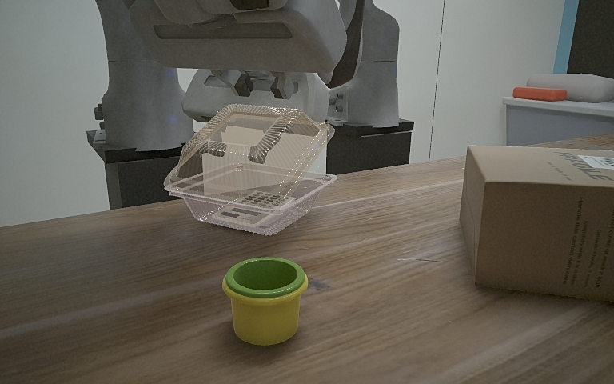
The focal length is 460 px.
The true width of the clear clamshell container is 0.16 meters.
